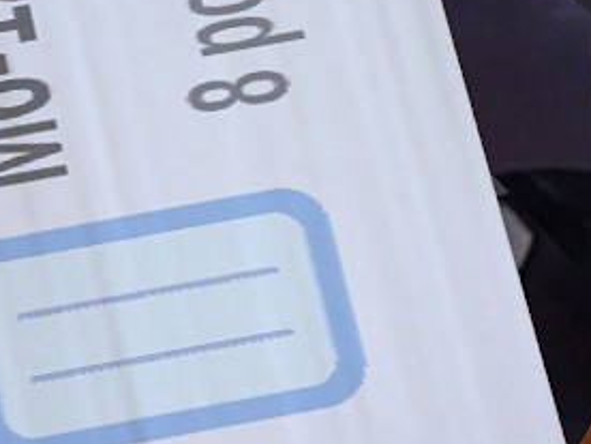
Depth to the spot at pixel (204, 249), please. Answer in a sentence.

Its depth is about 0.558 m.

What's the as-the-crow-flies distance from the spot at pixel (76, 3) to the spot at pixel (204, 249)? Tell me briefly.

~0.036 m

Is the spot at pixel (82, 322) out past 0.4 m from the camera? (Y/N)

Y

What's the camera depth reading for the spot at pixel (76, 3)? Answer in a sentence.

I'd estimate 0.575 m.

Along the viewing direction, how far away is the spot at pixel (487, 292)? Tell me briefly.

Maybe 0.556 m.

